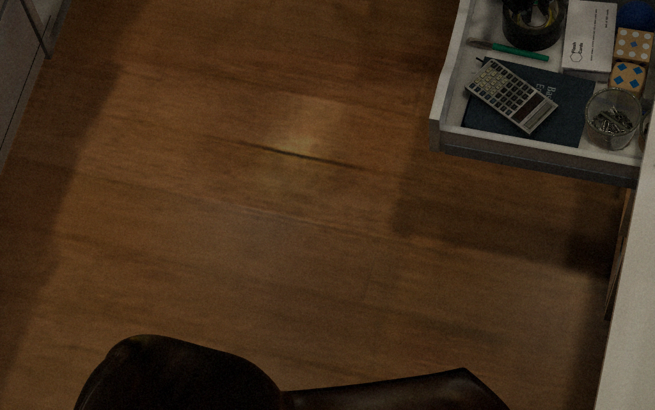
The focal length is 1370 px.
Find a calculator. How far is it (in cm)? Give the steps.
Position in the image: (490, 87)
Opposite edges: (477, 72), (544, 121)
Apparent span = √((544 − 477)² + (121 − 72)²) = 83 px
Actual span ≈ 13.4 cm
Distance from the camera = focal length × actual span / apparent span = 1370 × 13.4 / 83 = 221.2 cm
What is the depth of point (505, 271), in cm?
258.1
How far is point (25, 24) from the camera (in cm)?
270.6
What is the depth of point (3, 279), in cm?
264.1
